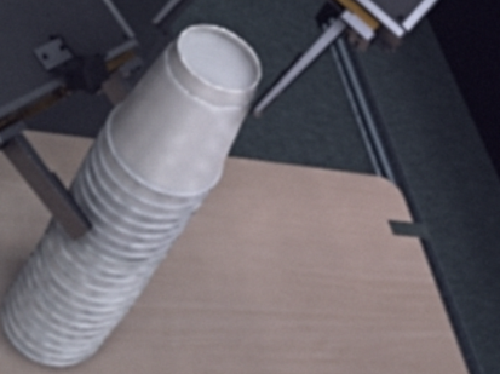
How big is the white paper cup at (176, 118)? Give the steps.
Actual span ≈ 11.7 cm
Opposite edges: (147, 188), (215, 26)
Apparent span = √((215 − 147)² + (188 − 26)²) = 176 px
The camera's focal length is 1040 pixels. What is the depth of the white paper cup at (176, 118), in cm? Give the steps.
Distance = focal length × actual span / apparent span = 1040 × 11.7 / 176 = 69.1 cm
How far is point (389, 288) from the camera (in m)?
1.104
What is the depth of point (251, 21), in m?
2.562
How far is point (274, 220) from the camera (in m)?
1.077
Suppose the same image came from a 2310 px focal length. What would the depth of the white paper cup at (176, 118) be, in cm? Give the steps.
Distance = focal length × actual span / apparent span = 2310 × 11.7 / 176 = 153.6 cm
